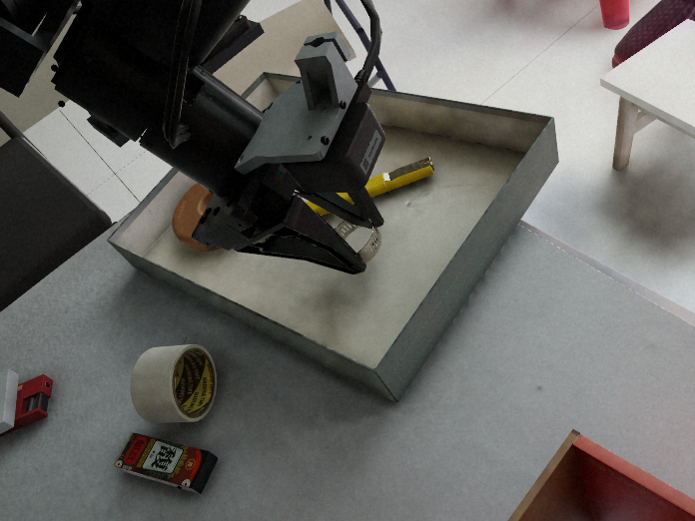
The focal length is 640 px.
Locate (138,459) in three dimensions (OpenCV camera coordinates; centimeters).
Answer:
(-13.3, 12.7, 41.5)

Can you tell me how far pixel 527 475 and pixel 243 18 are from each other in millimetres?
602

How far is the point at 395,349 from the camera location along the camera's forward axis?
36.1cm

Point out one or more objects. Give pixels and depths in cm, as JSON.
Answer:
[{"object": "white block", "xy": [2, 420], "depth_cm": 47.1}, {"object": "white tape roll", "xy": [162, 363], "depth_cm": 40.6}, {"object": "footstool", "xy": [684, 70], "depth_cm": 96.8}, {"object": "red patterned box", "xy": [167, 470], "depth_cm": 40.1}]

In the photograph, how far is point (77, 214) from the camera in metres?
0.892

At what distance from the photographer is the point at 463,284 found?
1.307 feet

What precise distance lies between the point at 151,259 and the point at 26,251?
0.418 metres

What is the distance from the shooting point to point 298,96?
345 mm

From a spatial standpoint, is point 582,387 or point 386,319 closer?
point 582,387

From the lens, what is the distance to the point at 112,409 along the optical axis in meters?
0.467

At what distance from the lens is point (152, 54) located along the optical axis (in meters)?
0.318

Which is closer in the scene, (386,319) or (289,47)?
(386,319)

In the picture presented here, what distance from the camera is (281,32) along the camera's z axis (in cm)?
121.9

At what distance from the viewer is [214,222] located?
0.368 metres

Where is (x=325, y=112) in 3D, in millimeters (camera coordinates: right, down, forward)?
(-11, -75, 325)

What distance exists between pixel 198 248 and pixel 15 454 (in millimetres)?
199

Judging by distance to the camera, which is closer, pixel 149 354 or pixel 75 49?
pixel 75 49

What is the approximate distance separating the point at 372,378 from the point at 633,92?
81.8 cm
